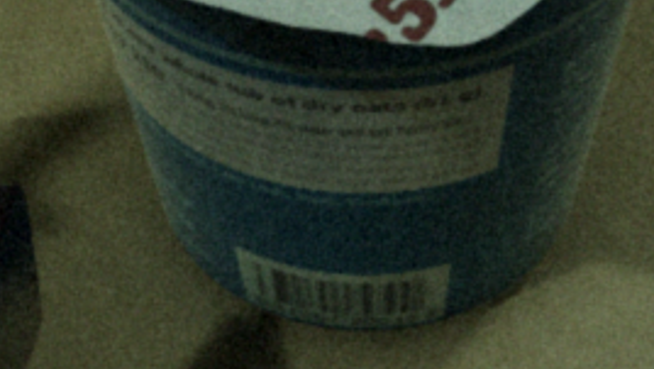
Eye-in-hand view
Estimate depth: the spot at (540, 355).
221 mm
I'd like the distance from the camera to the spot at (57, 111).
257 mm
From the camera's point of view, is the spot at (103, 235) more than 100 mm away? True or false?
true
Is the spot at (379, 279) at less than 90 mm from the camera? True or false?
false
